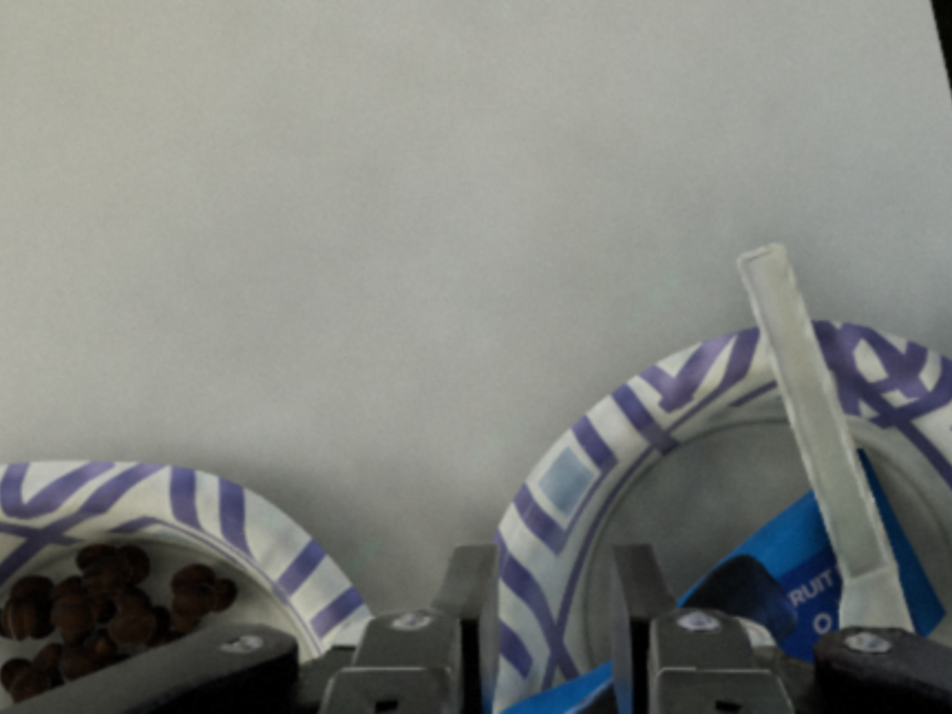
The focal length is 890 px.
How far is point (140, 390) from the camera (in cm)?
22.7
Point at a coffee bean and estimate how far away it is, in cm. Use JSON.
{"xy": [124, 567], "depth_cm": 21.4}
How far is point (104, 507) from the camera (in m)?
0.193
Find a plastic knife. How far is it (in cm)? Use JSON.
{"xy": [844, 509], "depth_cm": 19.8}
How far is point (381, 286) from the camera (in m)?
0.229
